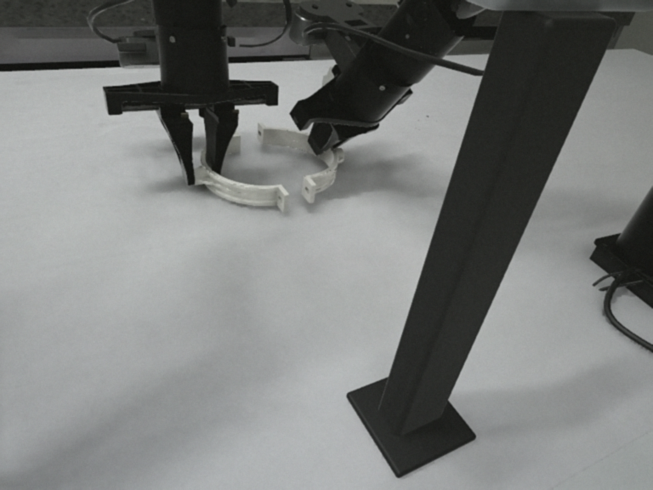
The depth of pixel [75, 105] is 605 millimeters.
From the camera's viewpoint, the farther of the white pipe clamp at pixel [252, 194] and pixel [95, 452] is the white pipe clamp at pixel [252, 194].
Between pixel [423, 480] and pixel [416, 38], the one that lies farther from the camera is pixel [416, 38].
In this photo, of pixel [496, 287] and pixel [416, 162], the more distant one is pixel [416, 162].
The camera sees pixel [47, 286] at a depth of 361 millimeters.
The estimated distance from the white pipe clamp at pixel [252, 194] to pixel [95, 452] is 262 millimeters.
